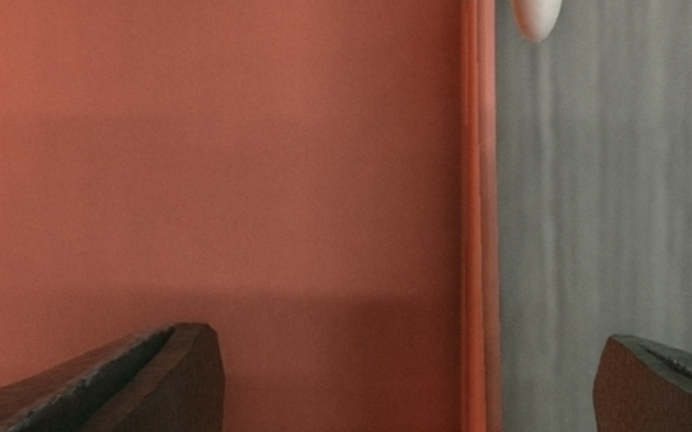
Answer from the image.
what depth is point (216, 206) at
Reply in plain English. It's about 16.4 centimeters away.
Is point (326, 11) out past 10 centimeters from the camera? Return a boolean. True
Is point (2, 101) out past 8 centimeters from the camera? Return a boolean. True
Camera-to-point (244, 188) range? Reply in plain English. Roughly 16.3 centimeters.
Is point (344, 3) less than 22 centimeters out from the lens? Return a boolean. True
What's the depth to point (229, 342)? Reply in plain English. 16.5 centimeters.
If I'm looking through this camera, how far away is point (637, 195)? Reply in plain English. 15.9 centimeters.
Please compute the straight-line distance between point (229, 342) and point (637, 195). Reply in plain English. Estimated: 6.9 centimeters.
